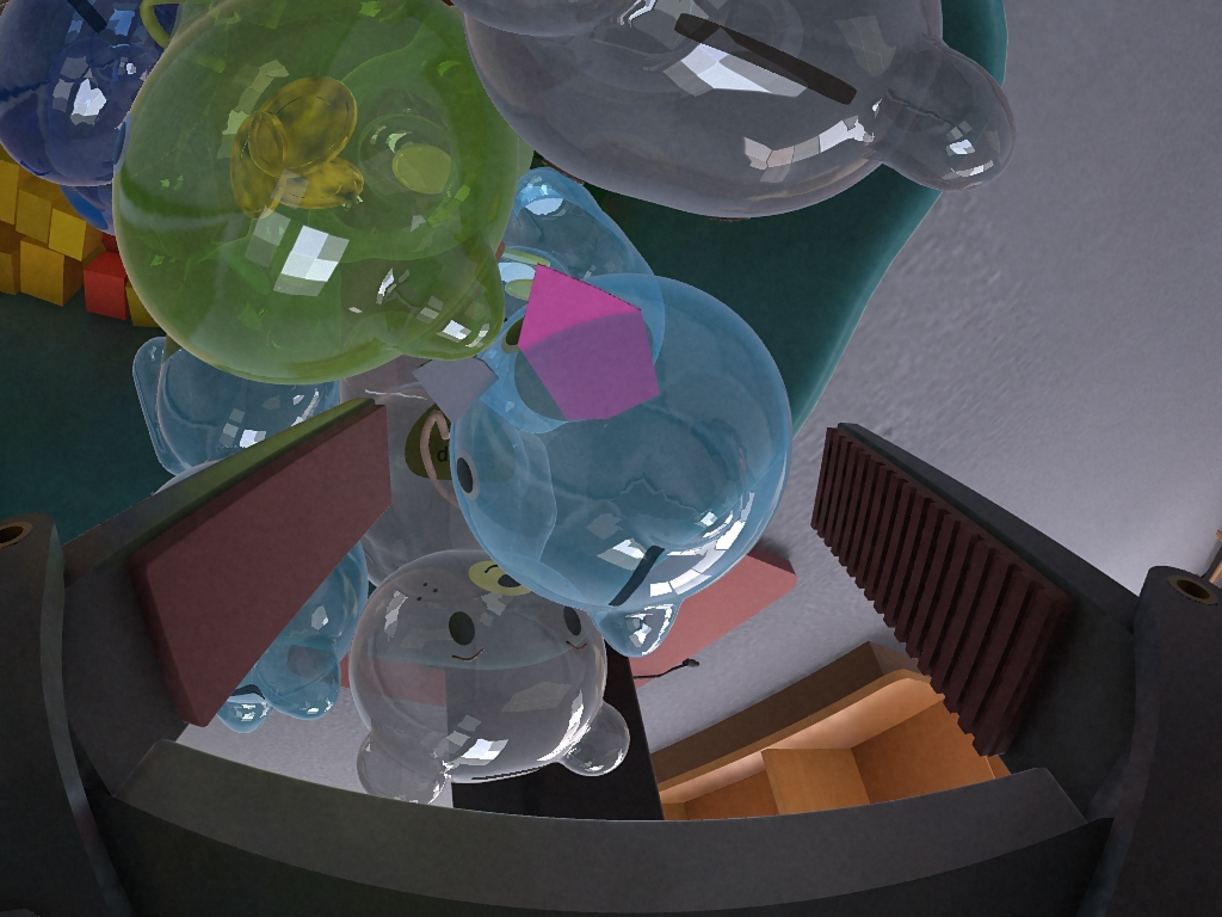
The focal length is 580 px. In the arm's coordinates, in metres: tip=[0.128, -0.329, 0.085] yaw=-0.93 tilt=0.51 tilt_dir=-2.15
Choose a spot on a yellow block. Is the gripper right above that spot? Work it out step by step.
Yellow block: pixel (42, 265)
Spot straight below the gripper: (549, 217)
Error right in the picture ≈ -0.280 m
Error up in the picture ≈ 0.012 m (as if seen from straight overhead; perspective puts the point's pixel below the landing spot)
Picture right, in the arm's axes = (cos(yaw), sin(yaw)) = (cos(-0.93), sin(-0.93)) = (0.598, -0.802)
Picture up, in the arm's axes = (-sin(yaw), cos(yaw)) = (0.802, 0.598)
Move = error right * picture right + error up * picture up = -0.280 * (0.598, -0.802) + 0.012 * (0.802, 0.598) = (-0.158, 0.232) m
Target = tip + move = (0.128, -0.329) + (-0.158, 0.232) = (-0.030, -0.097) m
Distance to move = sqrt((-0.158)^2 + 0.232^2) = 0.281 m
Lined up (within 0.02 m)? 0.281 >= 0.02, so no
